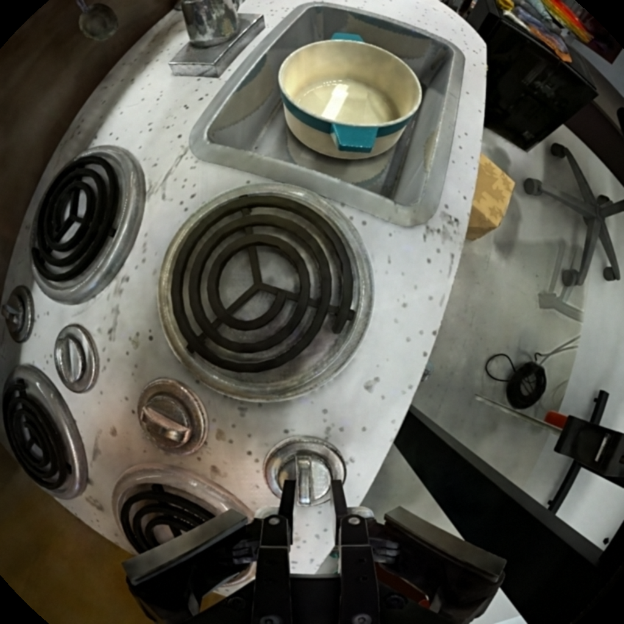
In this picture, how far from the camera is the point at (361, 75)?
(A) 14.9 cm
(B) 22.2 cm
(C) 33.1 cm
(B)
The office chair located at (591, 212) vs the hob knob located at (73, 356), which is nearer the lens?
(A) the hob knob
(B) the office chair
(A)
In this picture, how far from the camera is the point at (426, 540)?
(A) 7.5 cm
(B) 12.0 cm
(A)
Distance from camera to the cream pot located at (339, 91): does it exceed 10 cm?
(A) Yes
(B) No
(A)
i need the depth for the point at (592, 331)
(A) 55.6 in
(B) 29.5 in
(B)
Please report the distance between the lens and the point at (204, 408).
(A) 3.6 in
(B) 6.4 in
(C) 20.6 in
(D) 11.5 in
(B)
